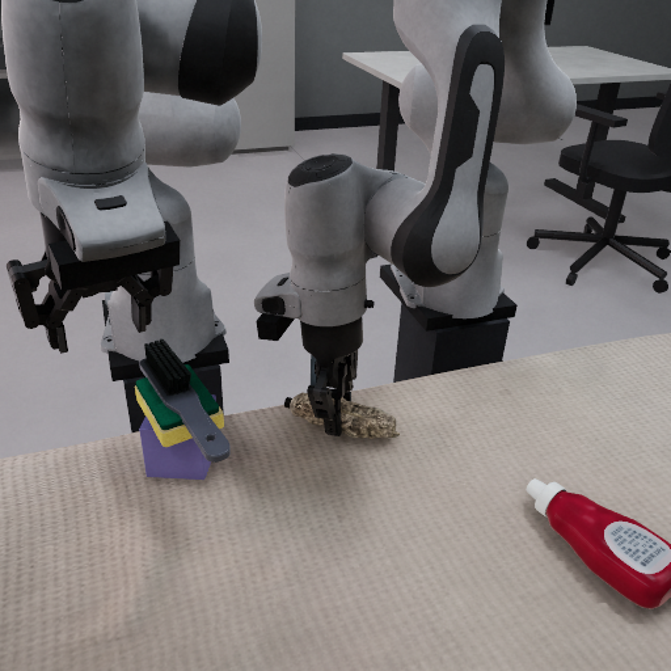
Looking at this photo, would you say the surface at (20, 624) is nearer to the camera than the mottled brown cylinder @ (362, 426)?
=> yep
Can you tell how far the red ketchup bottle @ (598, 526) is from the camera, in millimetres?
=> 713
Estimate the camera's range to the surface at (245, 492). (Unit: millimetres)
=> 795
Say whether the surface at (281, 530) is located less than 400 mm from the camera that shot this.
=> nope
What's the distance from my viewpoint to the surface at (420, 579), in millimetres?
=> 699
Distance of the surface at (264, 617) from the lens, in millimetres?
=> 655
